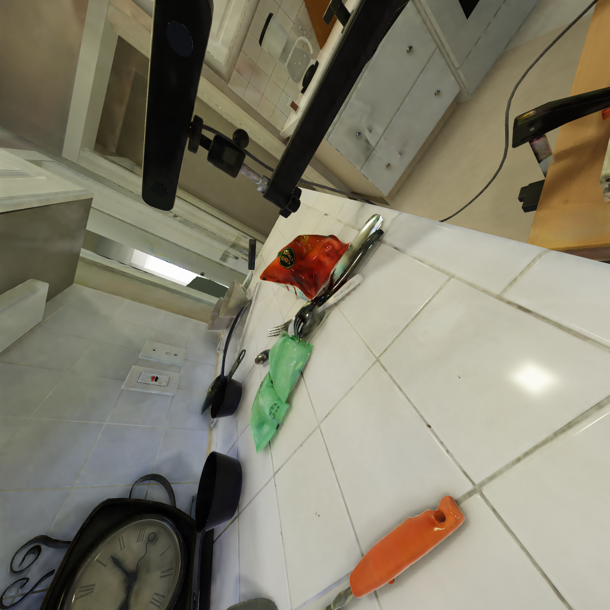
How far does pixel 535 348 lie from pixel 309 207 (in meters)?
0.522

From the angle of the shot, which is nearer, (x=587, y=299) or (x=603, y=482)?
(x=603, y=482)

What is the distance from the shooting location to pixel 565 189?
248 millimetres

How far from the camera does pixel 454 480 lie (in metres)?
0.142

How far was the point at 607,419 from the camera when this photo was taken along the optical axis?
10.5 centimetres

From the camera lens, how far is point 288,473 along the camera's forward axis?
270mm

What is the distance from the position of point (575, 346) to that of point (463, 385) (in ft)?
0.202

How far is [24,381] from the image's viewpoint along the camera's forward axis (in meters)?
0.433

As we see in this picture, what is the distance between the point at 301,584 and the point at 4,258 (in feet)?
2.261

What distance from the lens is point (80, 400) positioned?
0.458 meters

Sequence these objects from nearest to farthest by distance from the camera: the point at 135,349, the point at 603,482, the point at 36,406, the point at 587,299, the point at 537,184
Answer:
1. the point at 603,482
2. the point at 587,299
3. the point at 537,184
4. the point at 36,406
5. the point at 135,349

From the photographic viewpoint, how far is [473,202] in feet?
3.823

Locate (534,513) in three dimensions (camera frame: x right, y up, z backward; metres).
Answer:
(0.120, -0.109, -0.112)

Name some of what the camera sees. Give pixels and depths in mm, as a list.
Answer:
- black pan-shaped container [217,478]: 321 mm
- red snack bag [310,258]: 337 mm
- white utensil [348,284]: 294 mm

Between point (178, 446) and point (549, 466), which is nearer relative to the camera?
point (549, 466)

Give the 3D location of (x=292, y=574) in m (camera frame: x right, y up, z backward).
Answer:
(-0.012, -0.270, -0.215)

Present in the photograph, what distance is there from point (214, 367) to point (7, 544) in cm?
46.1

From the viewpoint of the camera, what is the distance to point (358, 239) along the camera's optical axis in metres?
0.302
